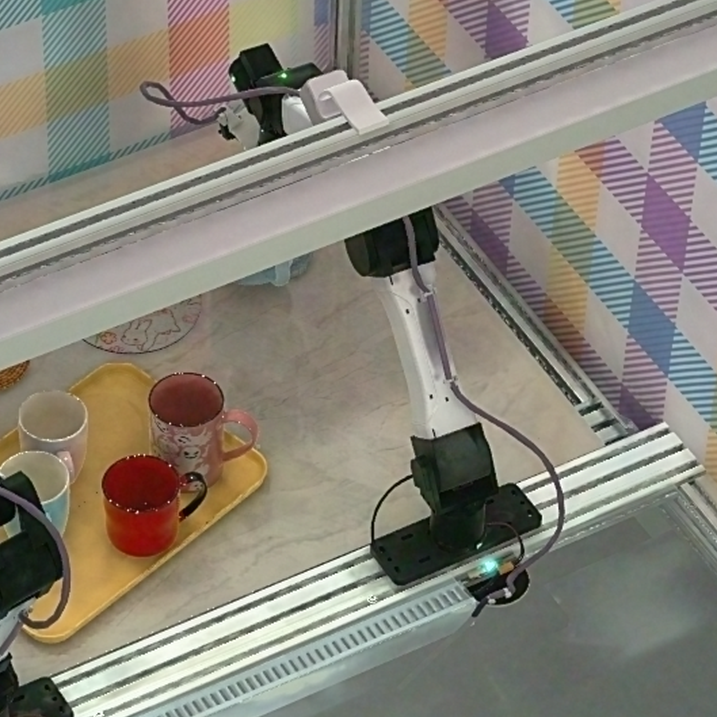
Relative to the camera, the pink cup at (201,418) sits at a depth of 436 centimeters.
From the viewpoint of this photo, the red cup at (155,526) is 423 centimeters away.
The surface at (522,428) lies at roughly 444 centimeters from the camera.
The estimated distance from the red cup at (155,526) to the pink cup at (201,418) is 19 centimeters.
